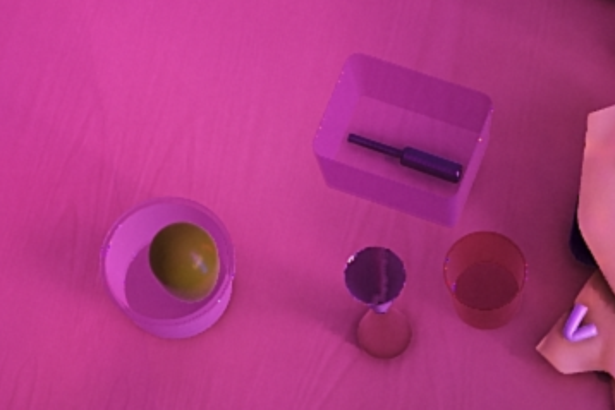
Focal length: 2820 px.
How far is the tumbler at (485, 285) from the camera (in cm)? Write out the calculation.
Real span ≈ 8.5 cm
Edge pixels: (485, 231), (485, 329)
Apparent span = 329 - 231 = 98 px
Distance = focal length × real span / apparent span = 2820 × 8.5 / 98 = 244.6 cm
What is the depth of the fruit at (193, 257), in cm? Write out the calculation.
Real span ≈ 5.7 cm
Edge pixels: (154, 277), (216, 246)
Apparent span = √((216 - 154)² + (277 - 246)²) = 69 px
Distance = focal length × real span / apparent span = 2820 × 5.7 / 69 = 233.0 cm
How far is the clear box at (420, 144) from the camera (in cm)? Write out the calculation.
Real span ≈ 13.5 cm
Edge pixels: (325, 113), (479, 164)
Apparent span = √((479 - 325)² + (164 - 113)²) = 162 px
Distance = focal length × real span / apparent span = 2820 × 13.5 / 162 = 235.0 cm
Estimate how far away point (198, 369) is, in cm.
238.2
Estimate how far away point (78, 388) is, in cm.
239.2
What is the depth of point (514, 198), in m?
2.397
